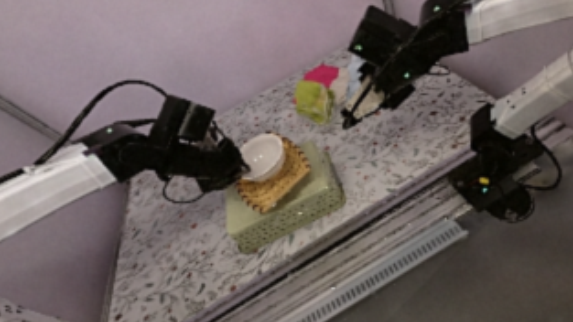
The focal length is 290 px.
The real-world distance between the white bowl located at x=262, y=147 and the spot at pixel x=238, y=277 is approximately 30.5 cm.
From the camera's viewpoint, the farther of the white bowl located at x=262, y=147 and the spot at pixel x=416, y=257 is the white bowl located at x=262, y=147.
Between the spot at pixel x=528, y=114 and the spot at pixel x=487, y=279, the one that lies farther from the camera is the spot at pixel x=487, y=279.
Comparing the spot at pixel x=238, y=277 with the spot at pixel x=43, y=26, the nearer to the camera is the spot at pixel x=238, y=277.
